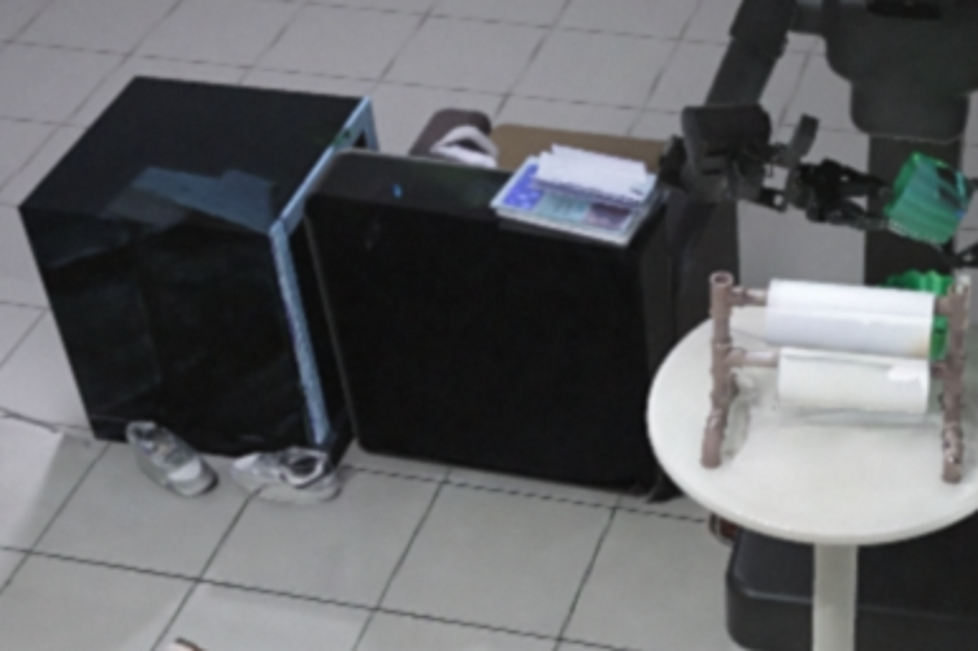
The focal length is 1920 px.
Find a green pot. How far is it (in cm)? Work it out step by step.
Position in the image: (936, 193)
Edges: (910, 237), (946, 164)
Apparent size = √((946 − 910)² + (237 − 164)²) = 81 px
True size ≈ 12.5 cm
Distance from the camera = focal length × true size ÷ apparent size = 1920 × 12.5 ÷ 81 = 296.3 cm
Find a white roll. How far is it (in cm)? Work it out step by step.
Position in the image: (890, 317)
Edges: (765, 312), (931, 326)
Apparent size = √((931 − 765)² + (326 − 312)²) = 167 px
True size ≈ 24.1 cm
Distance from the camera = focal length × true size ÷ apparent size = 1920 × 24.1 ÷ 167 = 277.1 cm
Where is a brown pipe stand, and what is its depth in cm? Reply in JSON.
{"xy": [710, 459], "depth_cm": 289.7}
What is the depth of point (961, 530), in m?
3.734
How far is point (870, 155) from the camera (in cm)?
334.3
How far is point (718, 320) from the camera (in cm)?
283.8
